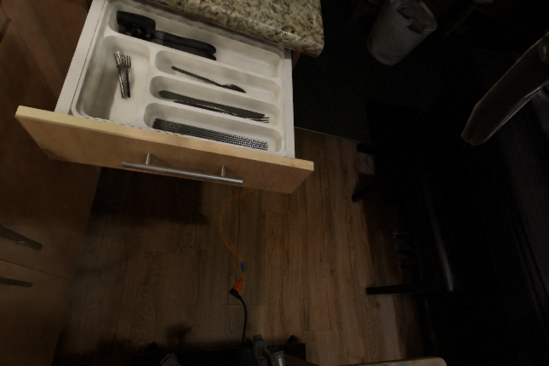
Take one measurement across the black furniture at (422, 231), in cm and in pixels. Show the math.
Physical span ≈ 57.5 cm
Endpoints: (411, 156), (431, 291)
Apparent span = sqrt((431 - 411)^2 + (291 - 156)^2) = 136 px
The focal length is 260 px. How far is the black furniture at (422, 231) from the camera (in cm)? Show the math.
Depth = focal length * physical span / apparent span = 260 * 57.5 / 136 = 109.9 cm
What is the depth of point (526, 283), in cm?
78.8
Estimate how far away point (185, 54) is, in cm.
54.3
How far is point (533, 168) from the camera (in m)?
0.902
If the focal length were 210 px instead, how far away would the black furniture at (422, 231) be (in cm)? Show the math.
Depth = focal length * physical span / apparent span = 210 * 57.5 / 136 = 88.8 cm
